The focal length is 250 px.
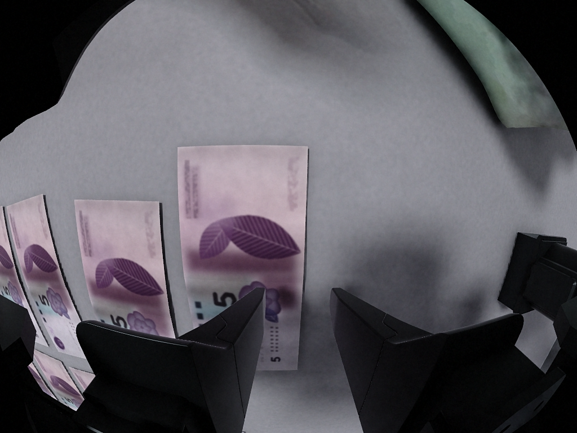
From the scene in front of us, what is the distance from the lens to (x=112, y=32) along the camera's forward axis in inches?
3.15

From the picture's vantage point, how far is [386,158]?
0.385 ft

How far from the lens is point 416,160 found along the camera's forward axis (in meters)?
0.12

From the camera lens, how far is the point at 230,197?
0.12 metres

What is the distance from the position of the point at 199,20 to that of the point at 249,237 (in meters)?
0.12

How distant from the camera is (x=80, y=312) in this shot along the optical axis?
12.4cm

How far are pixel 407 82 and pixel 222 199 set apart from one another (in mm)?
117

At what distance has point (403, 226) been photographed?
12.6 cm

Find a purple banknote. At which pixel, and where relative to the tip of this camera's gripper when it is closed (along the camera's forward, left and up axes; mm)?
(52, 312), offset (13, 194, -39)

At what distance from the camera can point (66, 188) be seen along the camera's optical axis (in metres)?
0.11

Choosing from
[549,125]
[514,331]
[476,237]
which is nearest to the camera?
[514,331]

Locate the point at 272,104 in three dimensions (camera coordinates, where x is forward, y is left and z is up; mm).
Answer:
(109, 8, 53)

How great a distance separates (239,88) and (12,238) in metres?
0.22

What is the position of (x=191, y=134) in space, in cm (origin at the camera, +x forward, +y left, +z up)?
(10.9, 4.7, 4.0)

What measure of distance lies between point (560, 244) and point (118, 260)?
1.008 feet

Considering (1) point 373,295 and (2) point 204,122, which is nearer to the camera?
(2) point 204,122

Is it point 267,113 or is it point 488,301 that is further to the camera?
point 488,301

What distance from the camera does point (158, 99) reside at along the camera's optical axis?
0.333ft
